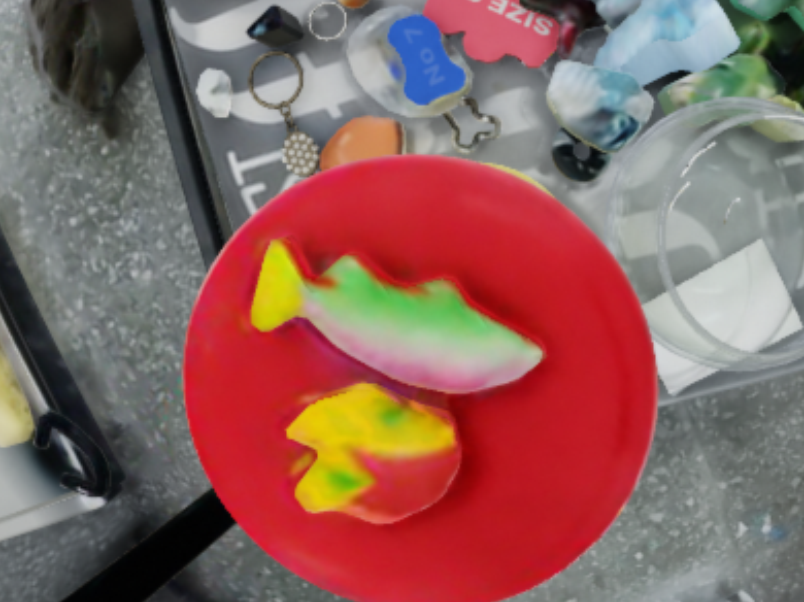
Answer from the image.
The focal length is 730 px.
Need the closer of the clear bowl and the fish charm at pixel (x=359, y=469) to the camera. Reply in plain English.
Depth-wise, of the clear bowl and the fish charm at pixel (x=359, y=469), the nearer is the fish charm.
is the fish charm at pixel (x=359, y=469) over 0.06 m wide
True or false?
false
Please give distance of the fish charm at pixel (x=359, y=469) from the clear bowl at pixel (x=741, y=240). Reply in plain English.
Between the fish charm at pixel (x=359, y=469) and the clear bowl at pixel (x=741, y=240), the distance is 0.199 m.
